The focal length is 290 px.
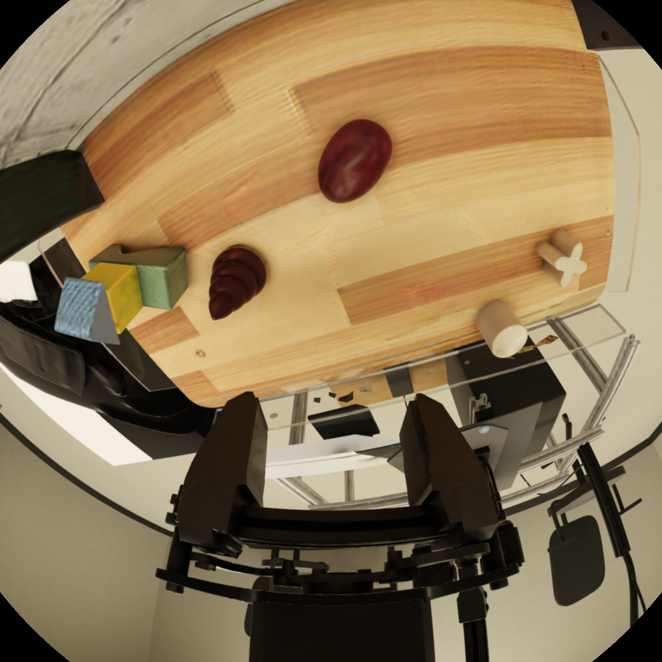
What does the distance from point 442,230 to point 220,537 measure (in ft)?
0.572

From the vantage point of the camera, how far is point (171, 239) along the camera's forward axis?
0.156m

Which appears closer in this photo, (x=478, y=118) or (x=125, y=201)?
(x=478, y=118)

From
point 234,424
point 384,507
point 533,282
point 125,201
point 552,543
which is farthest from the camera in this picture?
point 552,543

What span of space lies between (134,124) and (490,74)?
0.197 meters

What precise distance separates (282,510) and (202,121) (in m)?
0.175

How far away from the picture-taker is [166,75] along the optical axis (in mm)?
94

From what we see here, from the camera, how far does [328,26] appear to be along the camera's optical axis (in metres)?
0.085

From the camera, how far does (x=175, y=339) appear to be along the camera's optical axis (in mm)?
206

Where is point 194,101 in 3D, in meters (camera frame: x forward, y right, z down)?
(0.107, -0.072, -0.120)

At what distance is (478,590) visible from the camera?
161mm

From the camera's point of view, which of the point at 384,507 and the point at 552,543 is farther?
the point at 552,543

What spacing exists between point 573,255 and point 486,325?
0.251ft

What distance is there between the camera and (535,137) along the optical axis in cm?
11.2

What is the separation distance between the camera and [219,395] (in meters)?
0.246

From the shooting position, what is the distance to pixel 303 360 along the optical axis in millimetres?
217

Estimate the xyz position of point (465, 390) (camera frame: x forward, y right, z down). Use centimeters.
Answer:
(51.2, 26.0, 11.5)
